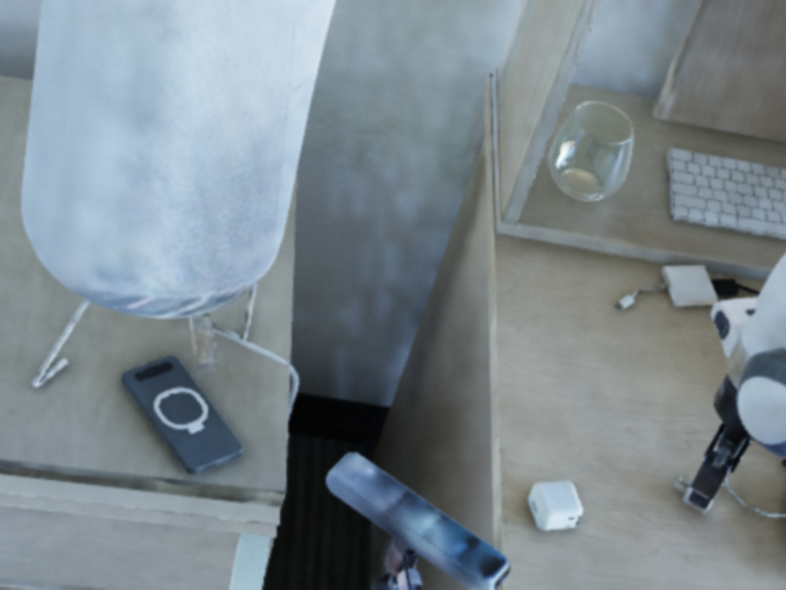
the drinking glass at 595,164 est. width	0.1 m.
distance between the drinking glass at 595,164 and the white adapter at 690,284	0.2 m.
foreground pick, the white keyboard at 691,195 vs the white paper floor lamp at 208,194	The white paper floor lamp.
